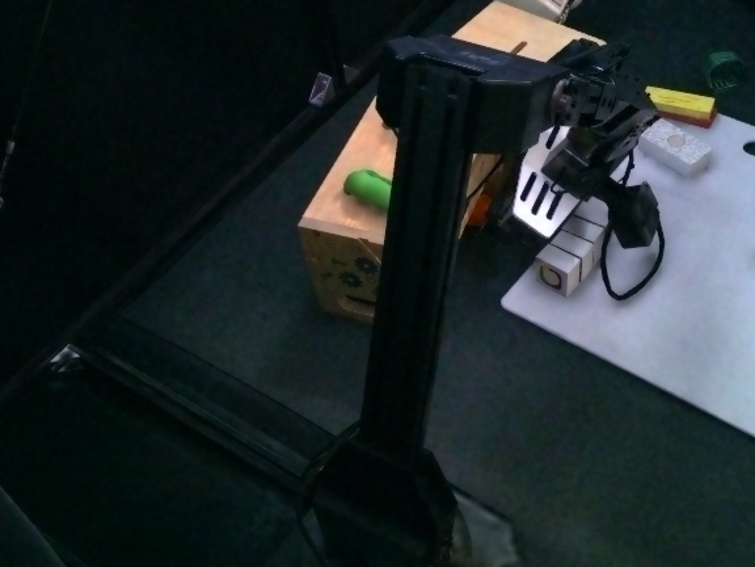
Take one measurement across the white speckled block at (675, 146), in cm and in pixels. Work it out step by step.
Actual span ≈ 4.3 cm
Opposite edges: (665, 165), (685, 131)
Apparent span = √((685 - 665)² + (165 - 131)²) = 39 px
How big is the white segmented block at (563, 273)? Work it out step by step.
Actual span ≈ 4.8 cm
Opposite edges: (536, 260), (579, 281)
Apparent span = √((579 - 536)² + (281 - 260)²) = 48 px
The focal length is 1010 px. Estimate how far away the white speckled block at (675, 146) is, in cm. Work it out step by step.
Depth = focal length × actual span / apparent span = 1010 × 4.3 / 39 = 111.4 cm
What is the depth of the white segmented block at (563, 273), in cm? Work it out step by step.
Depth = focal length × actual span / apparent span = 1010 × 4.8 / 48 = 101.0 cm
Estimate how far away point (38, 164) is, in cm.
90.4
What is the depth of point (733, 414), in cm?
87.5
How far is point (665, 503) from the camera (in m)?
0.834
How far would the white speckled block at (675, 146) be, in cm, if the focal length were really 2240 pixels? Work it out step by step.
Depth = focal length × actual span / apparent span = 2240 × 4.3 / 39 = 247.0 cm
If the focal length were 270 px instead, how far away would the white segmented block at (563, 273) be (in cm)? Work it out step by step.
Depth = focal length × actual span / apparent span = 270 × 4.8 / 48 = 27.0 cm
